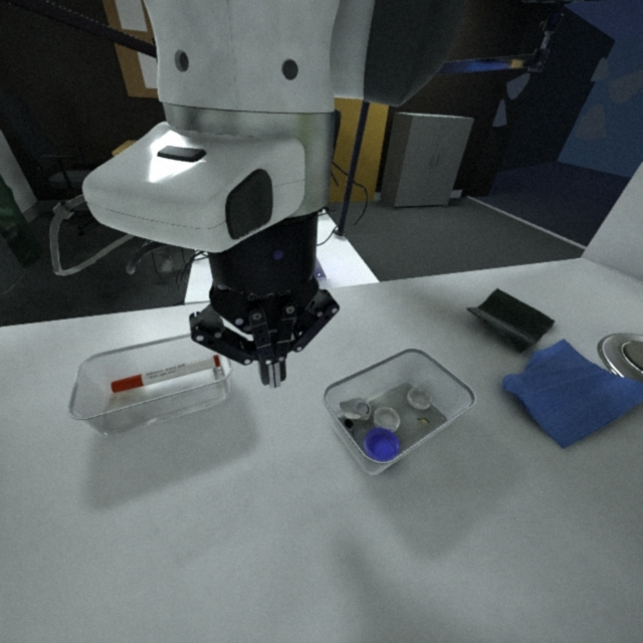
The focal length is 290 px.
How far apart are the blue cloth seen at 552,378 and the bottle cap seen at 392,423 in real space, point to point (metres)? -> 0.272
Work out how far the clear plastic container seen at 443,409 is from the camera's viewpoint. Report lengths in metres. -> 0.393
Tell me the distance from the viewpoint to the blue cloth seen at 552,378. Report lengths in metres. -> 0.442
